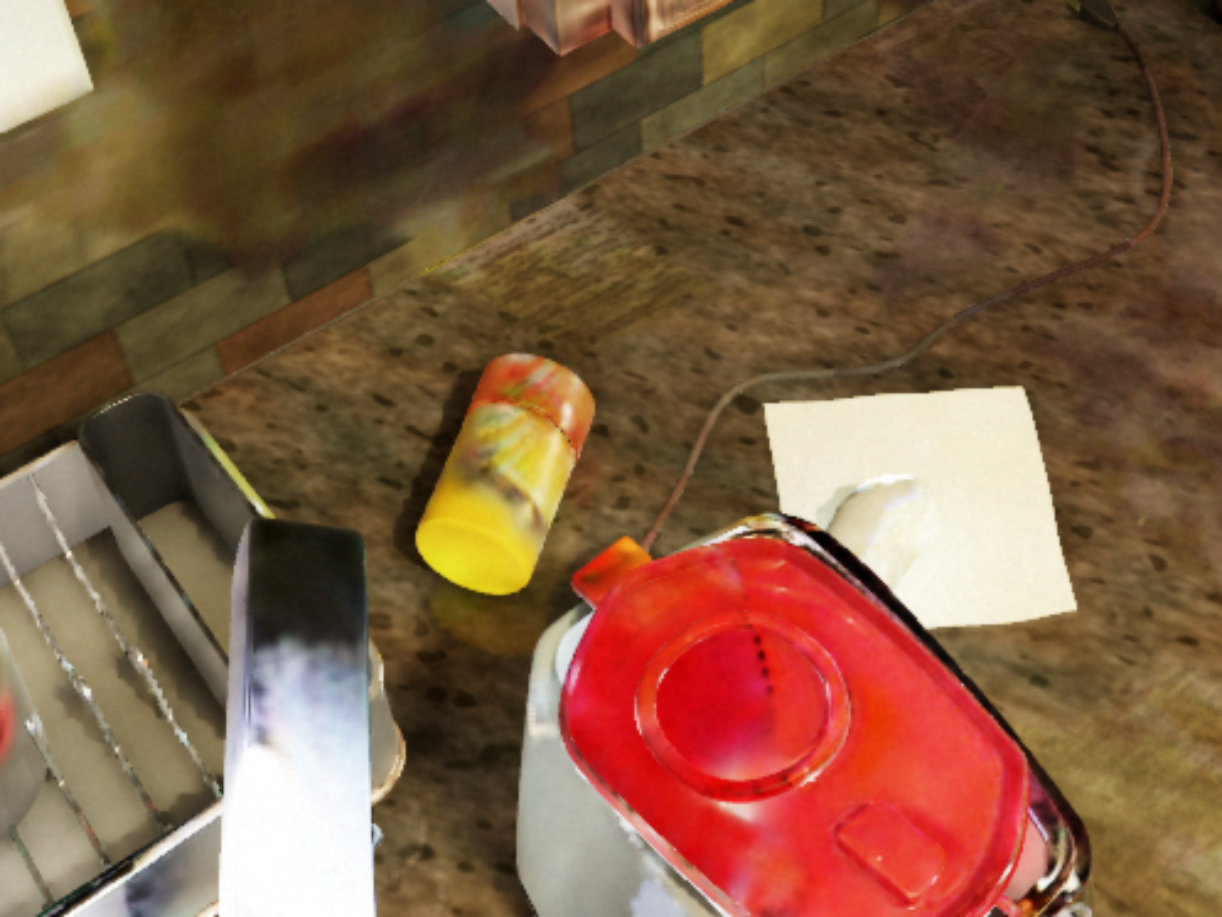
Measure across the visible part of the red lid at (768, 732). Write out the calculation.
Physical size ≈ 17.2 cm
Edges: (560, 729), (1007, 736)
Size in the image = √((1007 - 560)² + (736 - 729)²) = 447 px
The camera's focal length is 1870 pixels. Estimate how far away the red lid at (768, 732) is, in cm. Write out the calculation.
Distance = focal length × physical size / size in the image = 1870 × 17.2 / 447 = 72.0 cm
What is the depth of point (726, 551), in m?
0.777
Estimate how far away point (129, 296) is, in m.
1.017
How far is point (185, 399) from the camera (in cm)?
109.1
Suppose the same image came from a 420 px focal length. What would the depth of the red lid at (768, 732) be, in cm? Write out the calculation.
Distance = focal length × physical size / size in the image = 420 × 17.2 / 447 = 16.2 cm
